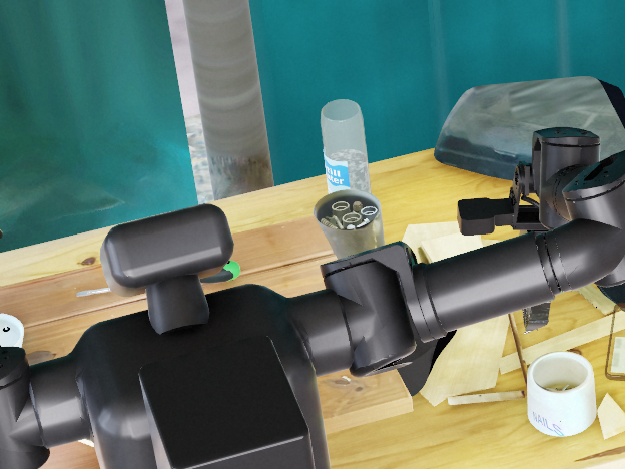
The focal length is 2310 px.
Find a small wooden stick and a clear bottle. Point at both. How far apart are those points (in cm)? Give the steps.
Small wooden stick: at (521, 396), depth ≈ 339.5 cm
Clear bottle: at (340, 135), depth ≈ 367.9 cm
Offset in the image plane ≈ 47.9 cm
Depth offset = 367.9 − 339.5 = 28.4 cm
Total distance = √(offset in the image plane² + depth offset²) = √(47.9² + 28.4²) = 55.7 cm
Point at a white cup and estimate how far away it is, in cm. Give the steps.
Pixel: (542, 414)
Edges: (559, 350), (563, 435)
Apparent span = √((563 − 559)² + (435 − 350)²) = 85 px
Real span ≈ 12.4 cm
Depth = focal length × real span / apparent span = 2310 × 12.4 / 85 = 337.0 cm
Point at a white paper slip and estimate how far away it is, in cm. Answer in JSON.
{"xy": [621, 365], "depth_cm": 343.5}
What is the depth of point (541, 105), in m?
3.88
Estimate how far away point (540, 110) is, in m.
3.86
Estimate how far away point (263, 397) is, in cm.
245.5
